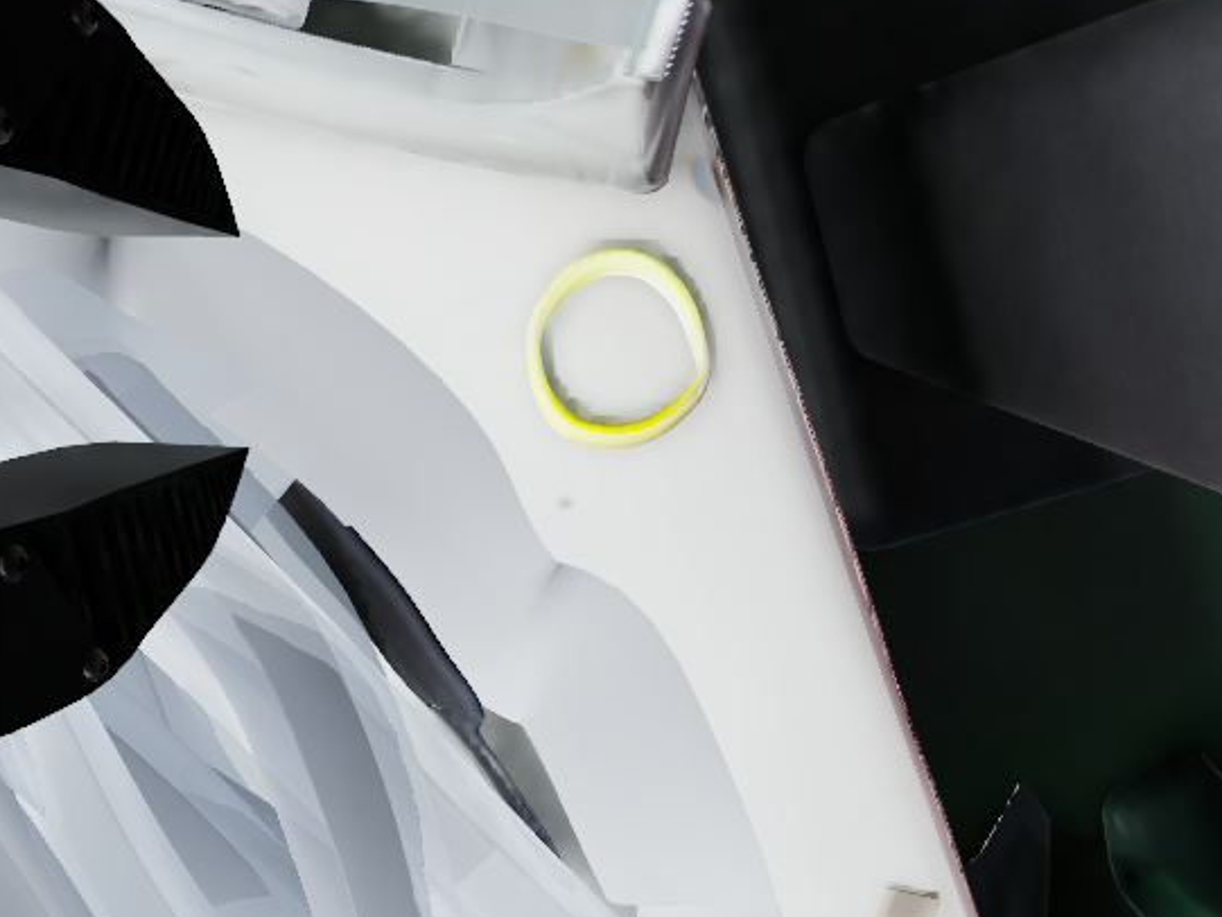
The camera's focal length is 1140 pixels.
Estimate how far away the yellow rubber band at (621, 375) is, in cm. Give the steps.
True size: about 6.5 cm
Opposite edges: (590, 251), (639, 444)
Size in the image = sqrt((639 - 590)^2 + (444 - 251)^2) = 199 px
Depth = focal length * true size / size in the image = 1140 * 6.5 / 199 = 37.2 cm
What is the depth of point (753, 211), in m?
0.833
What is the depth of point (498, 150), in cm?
34.9
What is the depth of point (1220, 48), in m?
0.322
